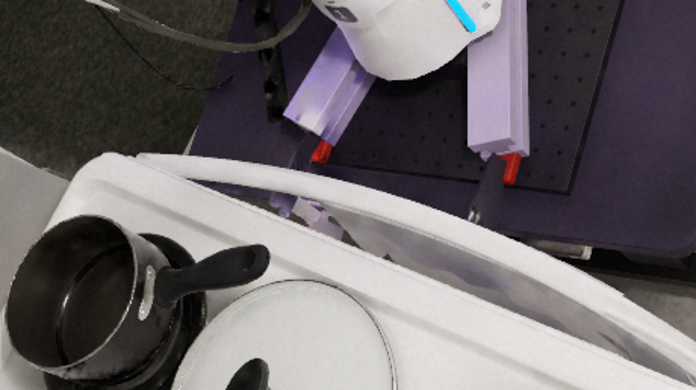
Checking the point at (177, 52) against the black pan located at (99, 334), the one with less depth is the black pan located at (99, 334).
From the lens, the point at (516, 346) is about 1.18 m away.
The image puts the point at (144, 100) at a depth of 2.81 m.
